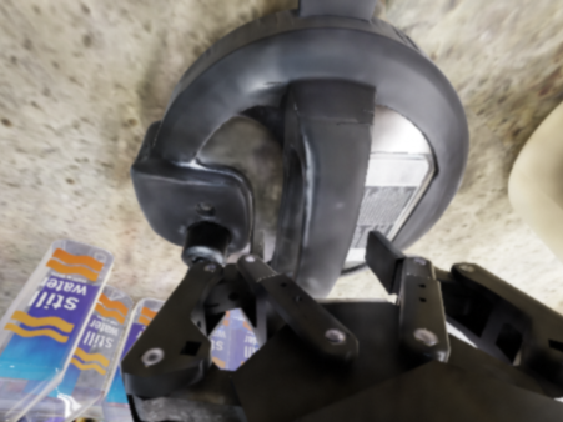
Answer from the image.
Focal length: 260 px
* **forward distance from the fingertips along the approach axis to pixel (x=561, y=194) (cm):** 0.6
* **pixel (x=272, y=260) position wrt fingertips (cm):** left: 2.5, down: 3.7, forward: 4.2
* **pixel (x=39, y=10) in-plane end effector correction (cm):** left: 15.2, up: 12.9
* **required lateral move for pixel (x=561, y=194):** right
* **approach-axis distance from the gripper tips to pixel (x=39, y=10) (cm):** 1.9
